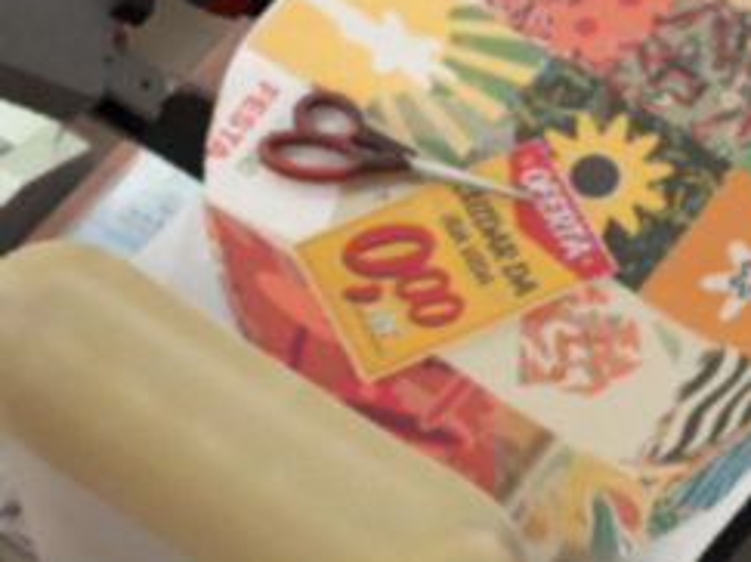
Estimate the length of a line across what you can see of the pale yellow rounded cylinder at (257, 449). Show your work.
Actual span ≈ 13.0 cm
Opposite edges: (185, 558), (305, 377)
Apparent span = √((305 − 185)² + (558 − 377)²) = 217 px
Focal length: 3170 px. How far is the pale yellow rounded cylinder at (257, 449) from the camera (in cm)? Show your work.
Depth = focal length × actual span ÷ apparent span = 3170 × 13.0 ÷ 217 = 189.9 cm
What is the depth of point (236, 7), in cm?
228.1
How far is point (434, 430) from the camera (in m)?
1.995
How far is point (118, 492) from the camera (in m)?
1.891
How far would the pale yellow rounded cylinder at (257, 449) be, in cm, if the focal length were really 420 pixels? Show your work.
Depth = focal length × actual span ÷ apparent span = 420 × 13.0 ÷ 217 = 25.2 cm
